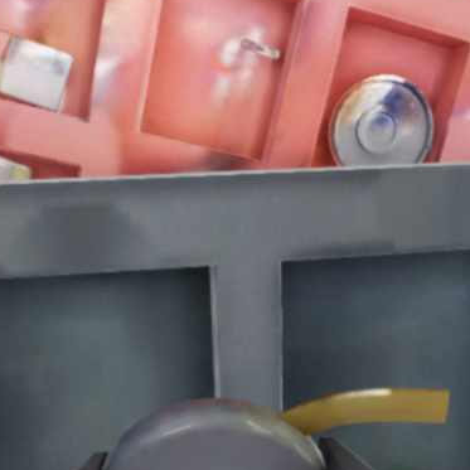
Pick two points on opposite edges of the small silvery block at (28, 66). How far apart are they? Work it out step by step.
Real size ≈ 2.2 cm
Edges: (17, 99), (37, 42)
Size in the image = √((37 - 17)² + (99 - 42)²) = 60 px
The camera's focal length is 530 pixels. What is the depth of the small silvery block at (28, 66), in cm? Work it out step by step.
Distance from the camera = focal length · real size / size in the image = 530 · 2.2 / 60 = 19.4 cm
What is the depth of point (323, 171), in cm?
17.0
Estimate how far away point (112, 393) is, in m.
0.213
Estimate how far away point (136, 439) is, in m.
0.093
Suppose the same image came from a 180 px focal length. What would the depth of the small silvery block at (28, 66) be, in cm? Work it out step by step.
Distance from the camera = focal length · real size / size in the image = 180 · 2.2 / 60 = 6.6 cm
